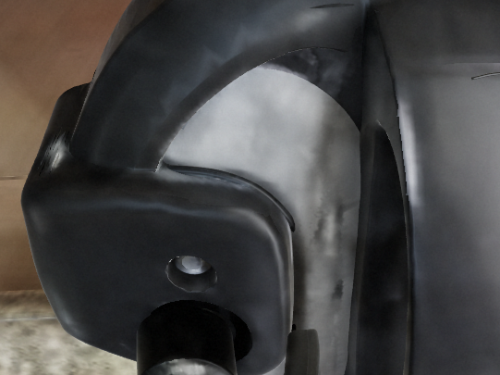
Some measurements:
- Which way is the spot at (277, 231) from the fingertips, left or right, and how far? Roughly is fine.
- Should be 0.04 m left.
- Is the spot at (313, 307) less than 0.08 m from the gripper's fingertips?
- yep
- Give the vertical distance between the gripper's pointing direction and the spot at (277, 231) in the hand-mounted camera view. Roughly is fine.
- 0.03 m up relative to the gripper axis.
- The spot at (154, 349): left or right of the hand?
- My answer: left.
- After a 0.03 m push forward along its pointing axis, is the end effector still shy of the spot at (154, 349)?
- nope
